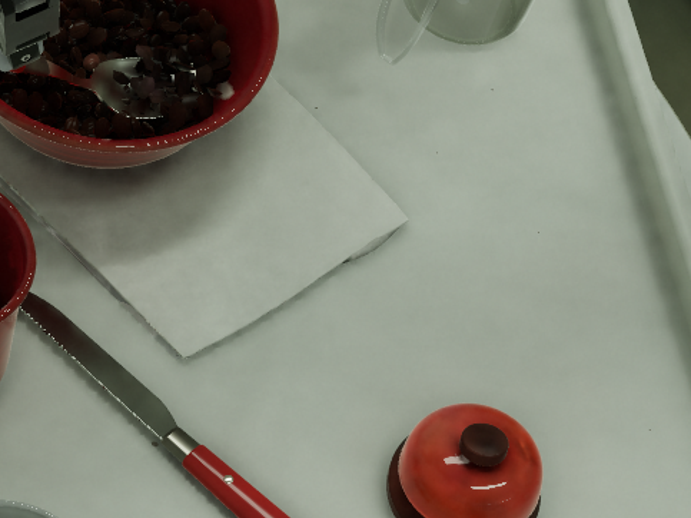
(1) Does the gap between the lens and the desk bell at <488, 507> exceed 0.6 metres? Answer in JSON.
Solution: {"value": true}
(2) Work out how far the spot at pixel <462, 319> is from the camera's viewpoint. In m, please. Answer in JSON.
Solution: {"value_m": 1.31}
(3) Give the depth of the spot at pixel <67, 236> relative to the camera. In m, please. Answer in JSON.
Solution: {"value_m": 1.29}
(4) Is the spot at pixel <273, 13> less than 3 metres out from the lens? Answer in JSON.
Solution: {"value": true}
